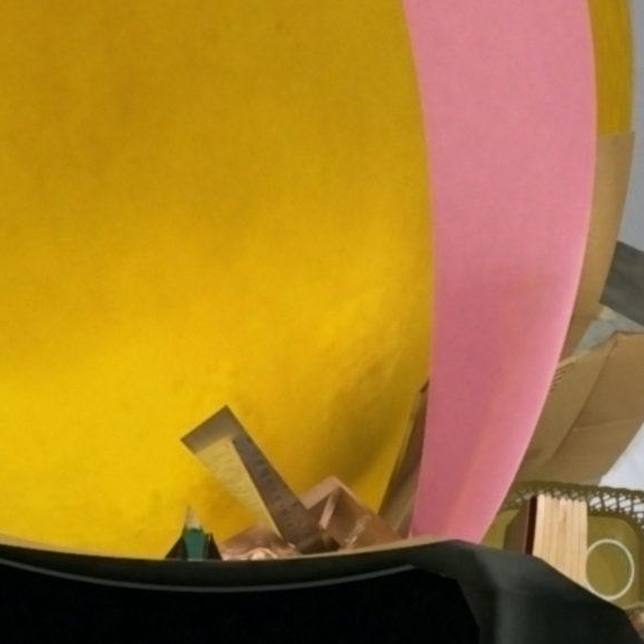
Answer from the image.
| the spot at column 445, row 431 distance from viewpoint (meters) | 0.182 |
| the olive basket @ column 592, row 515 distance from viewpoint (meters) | 0.422 |
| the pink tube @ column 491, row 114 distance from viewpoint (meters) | 0.090 |
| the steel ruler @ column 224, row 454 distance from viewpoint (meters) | 0.177 |
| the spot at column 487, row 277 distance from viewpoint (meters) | 0.123 |
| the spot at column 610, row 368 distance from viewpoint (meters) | 0.481 |
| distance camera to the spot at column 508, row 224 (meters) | 0.108 |
